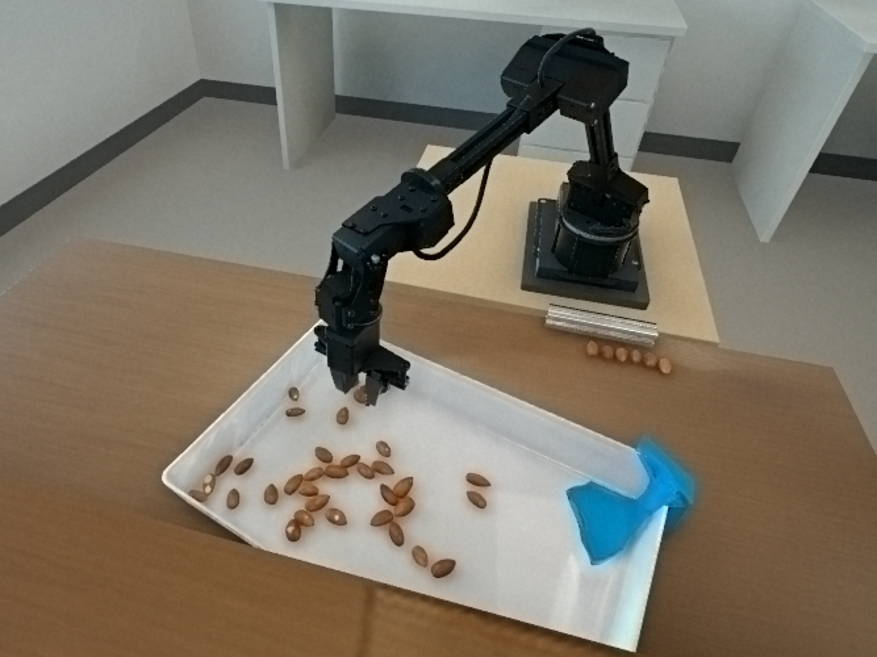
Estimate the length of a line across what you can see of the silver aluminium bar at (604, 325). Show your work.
True span ≈ 12.4 cm
Edge pixels: (547, 314), (658, 336)
Span in the image = sqrt((658 - 547)^2 + (336 - 314)^2) = 113 px
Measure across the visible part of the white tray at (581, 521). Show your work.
True span ≈ 38.5 cm
Edge pixels: (227, 409), (654, 568)
Span in the image = sqrt((654 - 227)^2 + (568 - 409)^2) = 456 px
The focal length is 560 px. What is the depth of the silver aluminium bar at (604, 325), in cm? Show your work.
Distance = focal length * true span / span in the image = 560 * 12.4 / 113 = 61.5 cm
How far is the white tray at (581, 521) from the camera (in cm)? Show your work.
Distance = focal length * true span / span in the image = 560 * 38.5 / 456 = 47.3 cm
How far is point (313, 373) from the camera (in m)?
0.614
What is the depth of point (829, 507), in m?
0.501
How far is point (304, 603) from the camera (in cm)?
32.2
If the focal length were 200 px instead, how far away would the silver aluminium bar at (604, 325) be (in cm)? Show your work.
Distance = focal length * true span / span in the image = 200 * 12.4 / 113 = 21.9 cm
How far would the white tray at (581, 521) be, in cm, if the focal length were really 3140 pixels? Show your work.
Distance = focal length * true span / span in the image = 3140 * 38.5 / 456 = 265.1 cm
